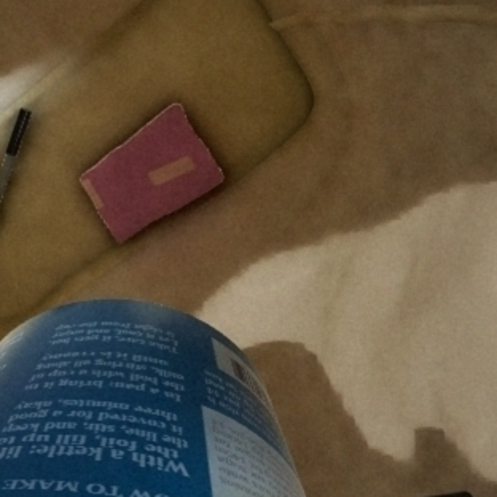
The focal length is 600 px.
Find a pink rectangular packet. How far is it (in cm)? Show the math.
Location: (179, 169)
Edge pixels: (95, 206), (200, 141)
Apparent size = sqrt((200 - 95)**2 + (206 - 141)**2) = 123 px
True size ~ 7.7 cm
Distance from the camera = focal length * true size / apparent size = 600 * 7.7 / 123 = 37.6 cm
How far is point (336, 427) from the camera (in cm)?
21.0
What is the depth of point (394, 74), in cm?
21.4
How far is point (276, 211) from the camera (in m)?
0.339
